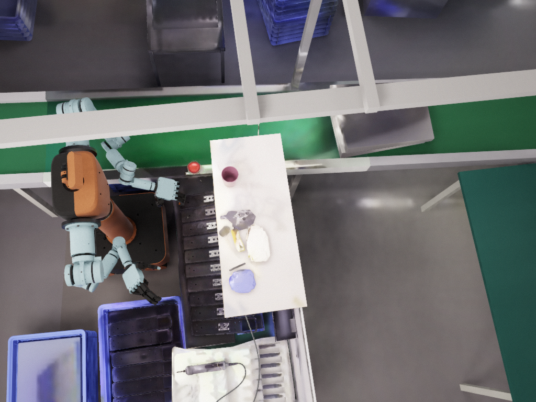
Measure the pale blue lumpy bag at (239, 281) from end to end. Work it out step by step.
True size: about 10.9 cm
Opposite edges: (229, 281), (254, 281)
Size in pixels = 254 - 229 = 25 px
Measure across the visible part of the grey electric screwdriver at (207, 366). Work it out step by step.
True size: about 29.7 cm
Opposite edges: (176, 372), (237, 362)
Size in pixels = sqrt((237 - 176)^2 + (372 - 362)^2) = 62 px
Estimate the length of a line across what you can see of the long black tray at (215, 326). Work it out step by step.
True size: about 26.8 cm
Opposite edges: (191, 328), (241, 325)
Size in pixels = sqrt((241 - 191)^2 + (328 - 325)^2) = 50 px
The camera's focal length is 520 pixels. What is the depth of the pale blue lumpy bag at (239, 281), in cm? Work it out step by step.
Distance from the camera = focal length * true size / size in pixels = 520 * 10.9 / 25 = 226.7 cm
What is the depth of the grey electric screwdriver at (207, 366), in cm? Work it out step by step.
Distance from the camera = focal length * true size / size in pixels = 520 * 29.7 / 62 = 249.1 cm
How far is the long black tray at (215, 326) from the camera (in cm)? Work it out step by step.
Distance from the camera = focal length * true size / size in pixels = 520 * 26.8 / 50 = 278.7 cm
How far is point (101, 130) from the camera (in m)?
1.587
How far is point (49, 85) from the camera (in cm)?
378.5
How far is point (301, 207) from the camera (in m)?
3.682
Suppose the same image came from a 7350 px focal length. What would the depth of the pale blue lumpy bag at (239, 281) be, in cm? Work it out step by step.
Distance from the camera = focal length * true size / size in pixels = 7350 * 10.9 / 25 = 3204.6 cm
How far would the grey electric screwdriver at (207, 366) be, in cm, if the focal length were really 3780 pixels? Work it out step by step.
Distance from the camera = focal length * true size / size in pixels = 3780 * 29.7 / 62 = 1810.7 cm
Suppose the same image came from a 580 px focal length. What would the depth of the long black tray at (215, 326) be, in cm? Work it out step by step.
Distance from the camera = focal length * true size / size in pixels = 580 * 26.8 / 50 = 310.9 cm
